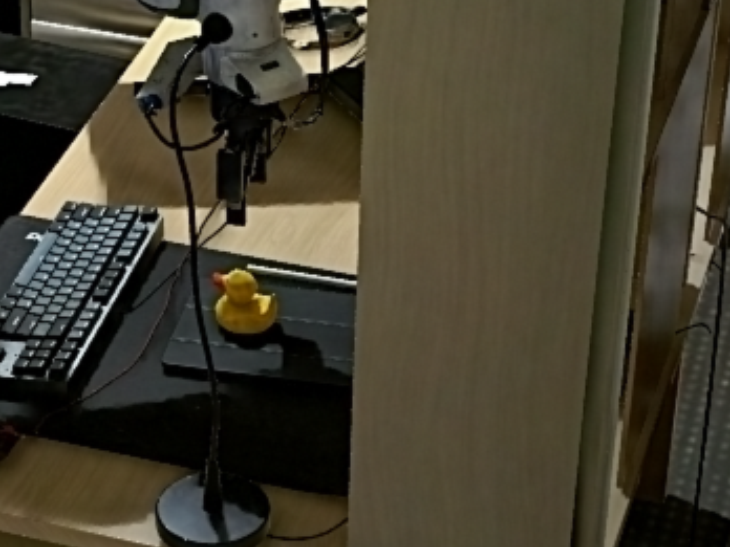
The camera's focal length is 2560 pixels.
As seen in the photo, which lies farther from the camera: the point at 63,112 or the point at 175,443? the point at 63,112
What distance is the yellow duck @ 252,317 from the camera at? roughly 2.90 metres
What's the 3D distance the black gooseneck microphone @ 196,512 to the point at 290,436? roughly 0.18 metres
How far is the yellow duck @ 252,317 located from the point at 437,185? roughly 0.64 metres
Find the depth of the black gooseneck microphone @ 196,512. roughly 2.65 metres
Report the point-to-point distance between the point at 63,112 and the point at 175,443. roughly 1.26 metres
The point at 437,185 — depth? roughly 2.31 metres
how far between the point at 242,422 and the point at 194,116 roughly 0.66 metres
